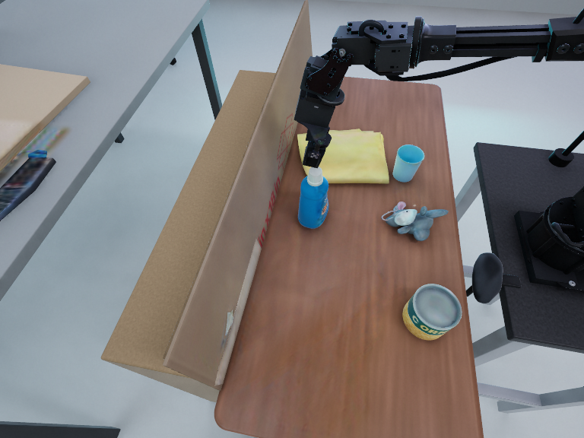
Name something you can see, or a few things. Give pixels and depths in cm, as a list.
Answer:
- blue detergent bottle (313, 211): 53.9 cm
- cardboard box (195, 258): 58.3 cm
- light blue cup (409, 154): 63.5 cm
- grey plush toy (413, 226): 56.0 cm

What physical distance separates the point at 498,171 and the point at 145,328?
72.1 centimetres

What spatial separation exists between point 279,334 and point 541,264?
433mm

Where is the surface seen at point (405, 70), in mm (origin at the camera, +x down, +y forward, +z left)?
(-153, 330, -117)

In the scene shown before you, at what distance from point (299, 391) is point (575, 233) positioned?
45.7 centimetres

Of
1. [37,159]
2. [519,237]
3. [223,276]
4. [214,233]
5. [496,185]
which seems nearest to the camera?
[214,233]

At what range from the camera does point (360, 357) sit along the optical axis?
1.521 feet

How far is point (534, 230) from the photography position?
528mm

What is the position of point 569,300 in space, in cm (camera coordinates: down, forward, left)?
(12.7, 49.8, -43.1)

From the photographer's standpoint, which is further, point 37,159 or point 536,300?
point 37,159

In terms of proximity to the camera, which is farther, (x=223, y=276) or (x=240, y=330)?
(x=240, y=330)

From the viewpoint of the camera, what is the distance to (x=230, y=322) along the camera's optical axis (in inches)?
17.68

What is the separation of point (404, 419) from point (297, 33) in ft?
2.353

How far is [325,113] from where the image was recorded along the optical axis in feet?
1.394

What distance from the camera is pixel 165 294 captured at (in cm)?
54.6

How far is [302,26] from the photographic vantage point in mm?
713

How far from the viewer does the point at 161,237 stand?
61.0 centimetres

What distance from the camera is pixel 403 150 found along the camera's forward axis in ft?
2.056
